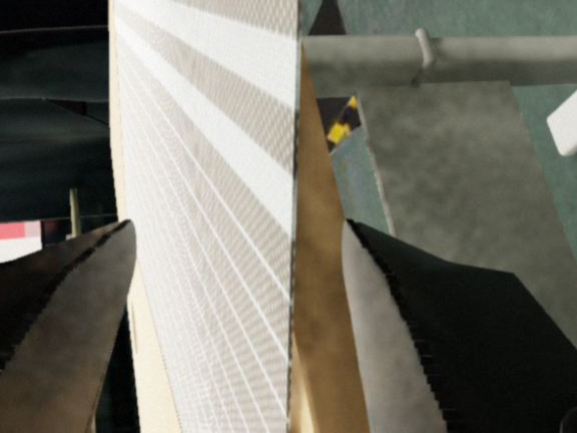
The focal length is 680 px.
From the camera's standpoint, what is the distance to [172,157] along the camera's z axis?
0.854 feet

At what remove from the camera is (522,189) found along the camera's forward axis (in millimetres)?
688

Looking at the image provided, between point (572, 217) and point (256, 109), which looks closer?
point (256, 109)

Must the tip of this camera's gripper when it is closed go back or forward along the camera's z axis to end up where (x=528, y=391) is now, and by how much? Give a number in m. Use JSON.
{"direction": "back", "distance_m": 0.054}

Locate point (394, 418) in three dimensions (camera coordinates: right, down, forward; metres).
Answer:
(0.009, 0.018, 0.061)

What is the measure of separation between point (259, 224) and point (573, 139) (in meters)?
0.862

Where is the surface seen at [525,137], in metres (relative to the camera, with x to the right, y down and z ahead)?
(0.247, -0.082, 0.717)

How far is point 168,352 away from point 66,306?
0.276 meters

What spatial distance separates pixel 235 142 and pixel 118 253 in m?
0.070

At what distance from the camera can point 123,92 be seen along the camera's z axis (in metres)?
0.487

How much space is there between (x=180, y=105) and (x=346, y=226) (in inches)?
5.70

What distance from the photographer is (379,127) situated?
678mm

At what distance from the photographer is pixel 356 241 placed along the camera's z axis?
0.087 m

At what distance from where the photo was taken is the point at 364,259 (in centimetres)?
8.0

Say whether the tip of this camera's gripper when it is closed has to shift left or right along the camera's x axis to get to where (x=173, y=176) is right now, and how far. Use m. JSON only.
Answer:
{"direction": "left", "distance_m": 0.037}

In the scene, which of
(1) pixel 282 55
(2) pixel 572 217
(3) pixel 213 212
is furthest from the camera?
(2) pixel 572 217

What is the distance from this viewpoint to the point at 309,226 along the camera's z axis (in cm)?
14.2

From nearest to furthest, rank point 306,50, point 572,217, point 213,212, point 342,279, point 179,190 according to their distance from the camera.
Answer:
point 342,279 < point 213,212 < point 179,190 < point 306,50 < point 572,217

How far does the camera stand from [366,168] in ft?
5.339

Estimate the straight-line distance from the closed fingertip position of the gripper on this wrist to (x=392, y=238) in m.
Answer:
0.026

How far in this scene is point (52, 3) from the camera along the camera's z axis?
6.012ft

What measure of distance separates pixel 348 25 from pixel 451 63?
101.8 centimetres

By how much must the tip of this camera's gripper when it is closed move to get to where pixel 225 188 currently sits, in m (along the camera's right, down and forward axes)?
(-0.008, -0.010, 0.067)

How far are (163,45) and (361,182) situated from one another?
1.422 meters

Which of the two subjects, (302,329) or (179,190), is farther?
(179,190)

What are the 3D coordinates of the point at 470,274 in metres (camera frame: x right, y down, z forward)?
(0.018, 0.006, 0.067)
